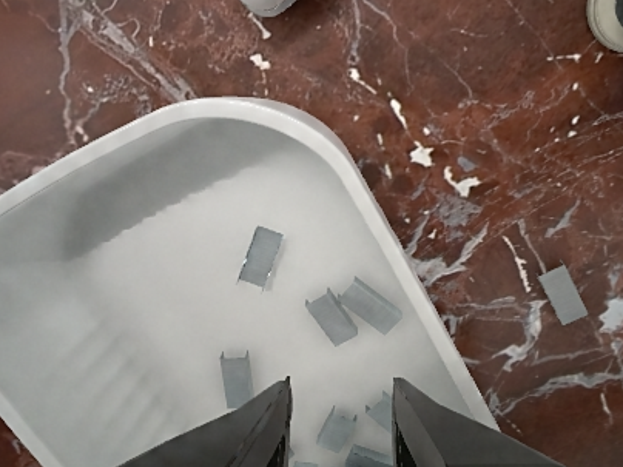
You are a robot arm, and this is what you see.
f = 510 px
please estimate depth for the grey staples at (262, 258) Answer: Around 25 cm.
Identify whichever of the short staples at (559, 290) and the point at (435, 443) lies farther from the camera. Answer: The short staples at (559, 290).
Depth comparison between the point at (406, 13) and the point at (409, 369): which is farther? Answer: The point at (409, 369).
